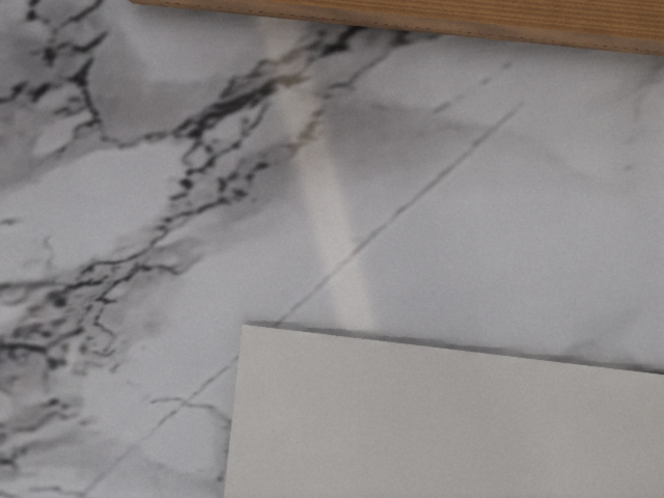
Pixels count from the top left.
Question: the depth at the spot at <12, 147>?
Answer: 18 centimetres.

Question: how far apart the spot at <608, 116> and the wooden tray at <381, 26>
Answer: 6 centimetres.

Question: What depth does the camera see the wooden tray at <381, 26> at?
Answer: 17 centimetres.

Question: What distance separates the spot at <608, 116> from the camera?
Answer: 17 centimetres.

